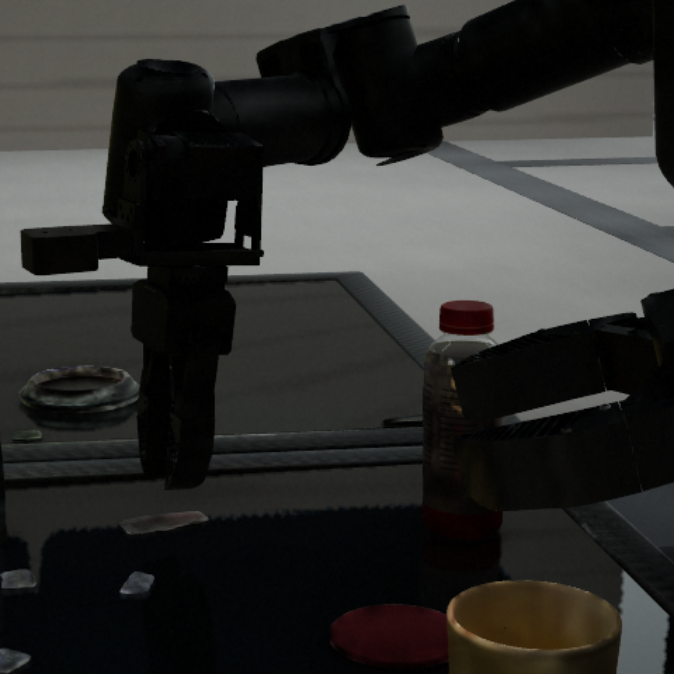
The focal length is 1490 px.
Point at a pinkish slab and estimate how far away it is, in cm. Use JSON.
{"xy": [163, 523], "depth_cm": 114.0}
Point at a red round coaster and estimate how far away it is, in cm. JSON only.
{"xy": [400, 642], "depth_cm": 93.0}
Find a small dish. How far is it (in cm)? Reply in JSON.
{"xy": [97, 393], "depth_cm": 144.3}
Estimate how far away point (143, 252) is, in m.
1.065
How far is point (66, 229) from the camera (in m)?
1.064
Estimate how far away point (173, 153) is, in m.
1.063
